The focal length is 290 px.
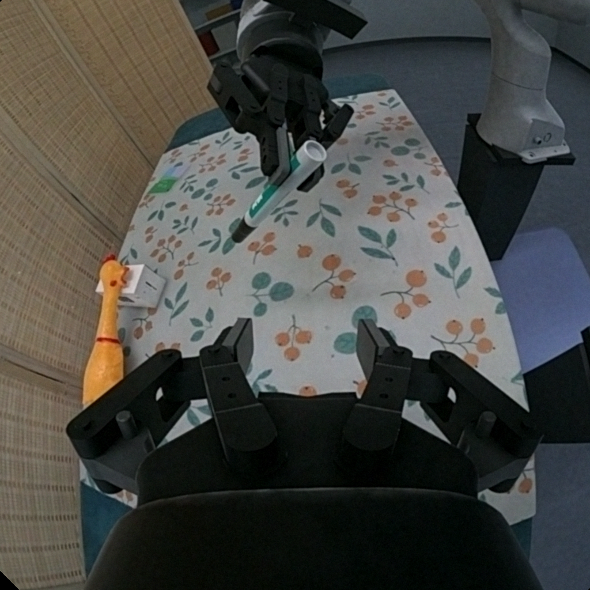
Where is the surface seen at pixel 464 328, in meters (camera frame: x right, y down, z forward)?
(0.210, 0.043, 0.312)

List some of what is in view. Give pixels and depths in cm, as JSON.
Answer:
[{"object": "marker", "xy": [312, 157], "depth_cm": 15.5}]

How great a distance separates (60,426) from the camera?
0.436 metres

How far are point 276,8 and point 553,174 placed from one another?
1.888 metres

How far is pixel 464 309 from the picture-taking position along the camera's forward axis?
32.2 cm

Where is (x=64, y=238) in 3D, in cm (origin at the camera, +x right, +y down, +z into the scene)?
(-61.4, -14.4, 57.9)

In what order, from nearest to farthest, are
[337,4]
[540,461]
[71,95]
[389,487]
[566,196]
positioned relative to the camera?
1. [389,487]
2. [337,4]
3. [71,95]
4. [540,461]
5. [566,196]

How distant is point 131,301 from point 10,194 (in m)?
0.446

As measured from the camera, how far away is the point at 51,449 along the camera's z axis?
1.270 feet

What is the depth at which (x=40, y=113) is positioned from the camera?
1.535ft

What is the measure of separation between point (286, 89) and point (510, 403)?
0.749 feet

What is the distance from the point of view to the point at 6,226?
15.56 inches

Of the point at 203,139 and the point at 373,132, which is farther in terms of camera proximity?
the point at 203,139

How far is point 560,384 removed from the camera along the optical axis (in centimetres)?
28.4

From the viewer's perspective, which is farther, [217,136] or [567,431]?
[217,136]

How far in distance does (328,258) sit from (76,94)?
1051 millimetres

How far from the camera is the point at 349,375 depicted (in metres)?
0.332

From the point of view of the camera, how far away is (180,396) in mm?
104
